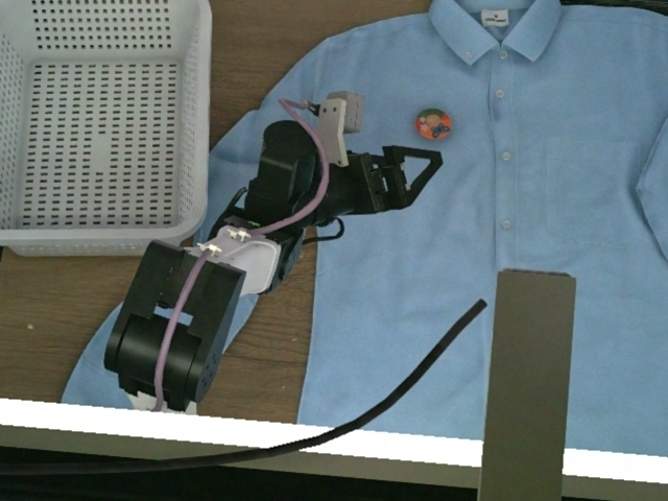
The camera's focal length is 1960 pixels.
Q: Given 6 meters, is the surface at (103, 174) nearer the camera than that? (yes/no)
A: Yes
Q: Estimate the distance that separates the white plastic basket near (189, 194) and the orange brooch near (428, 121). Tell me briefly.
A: That's roughly 0.31 meters.
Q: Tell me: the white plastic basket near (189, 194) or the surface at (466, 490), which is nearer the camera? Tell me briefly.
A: The surface at (466, 490) is closest.
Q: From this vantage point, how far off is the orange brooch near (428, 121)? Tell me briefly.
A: Roughly 2.34 meters from the viewpoint.
